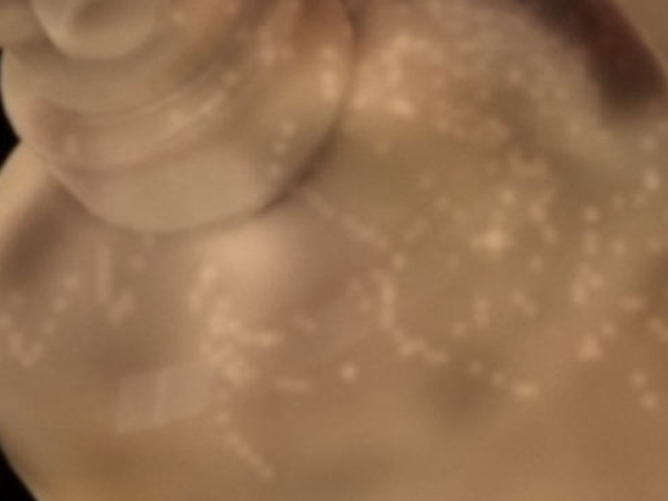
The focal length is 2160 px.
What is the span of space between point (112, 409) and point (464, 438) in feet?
0.13

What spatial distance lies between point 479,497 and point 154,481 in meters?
0.04

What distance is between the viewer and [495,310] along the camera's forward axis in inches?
8.90

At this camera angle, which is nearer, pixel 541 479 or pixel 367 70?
pixel 367 70

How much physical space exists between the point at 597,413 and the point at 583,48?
0.04 metres

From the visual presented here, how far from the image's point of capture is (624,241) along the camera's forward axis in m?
0.23

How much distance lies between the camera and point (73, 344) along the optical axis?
22.9 centimetres

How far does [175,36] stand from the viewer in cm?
20.8

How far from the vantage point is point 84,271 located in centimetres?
22.8

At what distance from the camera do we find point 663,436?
254 mm

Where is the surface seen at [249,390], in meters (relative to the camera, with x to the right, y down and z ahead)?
(-0.009, 0.015, 0.225)

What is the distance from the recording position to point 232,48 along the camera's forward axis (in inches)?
8.32

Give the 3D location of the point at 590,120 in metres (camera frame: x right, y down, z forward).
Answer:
(0.027, -0.014, 0.227)

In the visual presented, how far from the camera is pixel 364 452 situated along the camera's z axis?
23.3cm

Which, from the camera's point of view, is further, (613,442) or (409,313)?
(613,442)

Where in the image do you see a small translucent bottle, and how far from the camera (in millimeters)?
[252, 320], 223 millimeters

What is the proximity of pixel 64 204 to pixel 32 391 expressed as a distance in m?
0.02
